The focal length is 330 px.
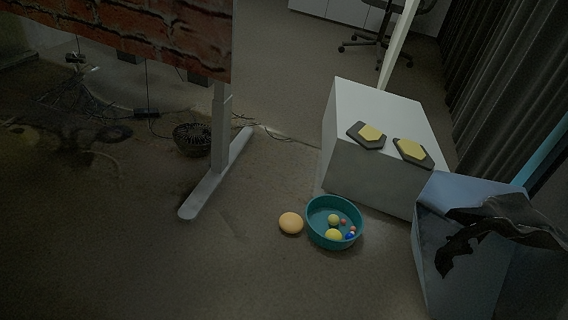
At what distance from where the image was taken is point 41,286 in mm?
989

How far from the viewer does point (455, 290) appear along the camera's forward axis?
3.371ft

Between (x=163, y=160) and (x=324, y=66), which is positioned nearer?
(x=163, y=160)

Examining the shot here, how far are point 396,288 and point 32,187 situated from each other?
140.6 centimetres

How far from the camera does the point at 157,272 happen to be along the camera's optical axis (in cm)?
107.9

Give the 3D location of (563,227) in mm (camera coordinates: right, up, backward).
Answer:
(806, -195, -946)

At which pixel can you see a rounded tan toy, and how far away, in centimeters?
(293, 220), 127.9 centimeters

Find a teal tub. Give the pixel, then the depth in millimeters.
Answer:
(345, 207), 1385 millimeters

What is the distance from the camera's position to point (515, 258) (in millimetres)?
1129

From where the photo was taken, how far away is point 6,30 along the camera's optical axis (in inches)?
71.13

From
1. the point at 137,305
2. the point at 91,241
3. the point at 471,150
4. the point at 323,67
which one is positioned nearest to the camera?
the point at 137,305

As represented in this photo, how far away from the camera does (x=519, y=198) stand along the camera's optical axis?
1017 mm

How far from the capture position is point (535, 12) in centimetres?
139.9

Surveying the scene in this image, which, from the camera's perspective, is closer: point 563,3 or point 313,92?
point 563,3

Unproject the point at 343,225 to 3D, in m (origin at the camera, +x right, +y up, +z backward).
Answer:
(0.245, -0.269, -1.350)

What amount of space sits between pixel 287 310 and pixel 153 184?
0.736m

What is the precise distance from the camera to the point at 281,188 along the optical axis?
4.789 feet

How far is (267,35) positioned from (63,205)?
2.124 m

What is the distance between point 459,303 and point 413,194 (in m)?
0.432

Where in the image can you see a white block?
(366, 127)

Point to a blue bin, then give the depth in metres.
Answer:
(489, 215), 0.911 metres
